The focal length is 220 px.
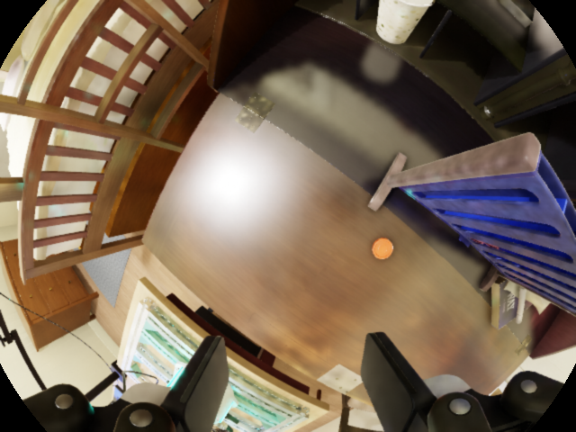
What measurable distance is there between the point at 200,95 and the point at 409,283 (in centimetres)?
121.3

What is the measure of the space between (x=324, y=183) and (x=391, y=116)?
14.3 centimetres

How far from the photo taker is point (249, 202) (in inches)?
13.15

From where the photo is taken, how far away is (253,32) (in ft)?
0.89

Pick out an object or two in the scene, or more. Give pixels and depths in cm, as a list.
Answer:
- thick book (499, 318): 24.5 cm
- blue slatted panel (491, 192): 11.2 cm

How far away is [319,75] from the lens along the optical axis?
11.40 inches

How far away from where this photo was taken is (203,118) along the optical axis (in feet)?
1.08

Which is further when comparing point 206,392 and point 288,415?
point 288,415

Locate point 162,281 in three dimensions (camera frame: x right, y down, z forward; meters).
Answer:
(-0.874, 0.454, 1.338)

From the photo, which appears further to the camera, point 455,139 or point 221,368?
point 455,139

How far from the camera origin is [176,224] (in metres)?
0.37

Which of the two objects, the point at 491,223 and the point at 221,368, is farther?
the point at 491,223

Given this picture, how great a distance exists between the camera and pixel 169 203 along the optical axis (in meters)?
0.36

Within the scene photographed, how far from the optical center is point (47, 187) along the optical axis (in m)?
0.47

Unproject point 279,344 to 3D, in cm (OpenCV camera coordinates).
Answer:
(-1.6, 23.4, 36.1)

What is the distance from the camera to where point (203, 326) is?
503mm

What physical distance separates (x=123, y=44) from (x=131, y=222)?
1.03 meters

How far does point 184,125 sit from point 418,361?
135.2 cm
